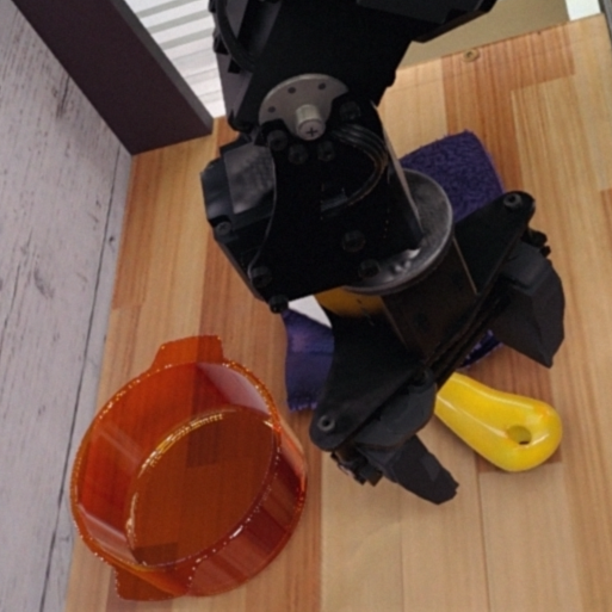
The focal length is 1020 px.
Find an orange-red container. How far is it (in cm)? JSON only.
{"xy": [146, 473], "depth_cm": 41.9}
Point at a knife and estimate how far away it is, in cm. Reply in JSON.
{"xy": [494, 409], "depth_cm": 36.0}
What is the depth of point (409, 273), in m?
0.257
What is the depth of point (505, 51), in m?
0.480
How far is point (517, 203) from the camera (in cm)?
30.9
